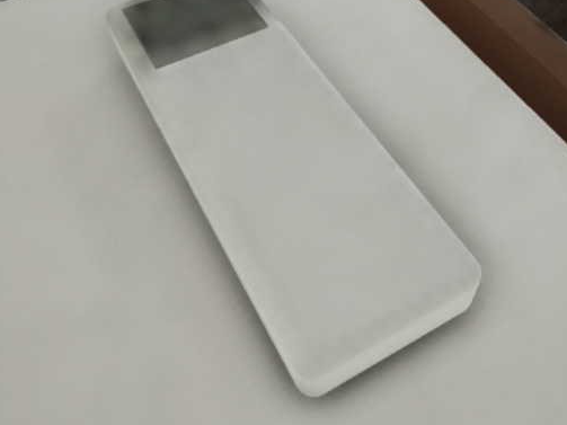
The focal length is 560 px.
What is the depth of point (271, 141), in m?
0.12
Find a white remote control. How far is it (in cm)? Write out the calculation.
Location: (239, 125)
Edges: (202, 208), (362, 122)
Apparent size = sqrt((362 - 202)^2 + (208 - 122)^2) = 182 px
Physical size: about 4.1 cm
Depth = focal length * physical size / apparent size = 560 * 4.1 / 182 = 12.6 cm
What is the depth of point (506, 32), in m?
0.20
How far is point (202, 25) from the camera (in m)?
0.15
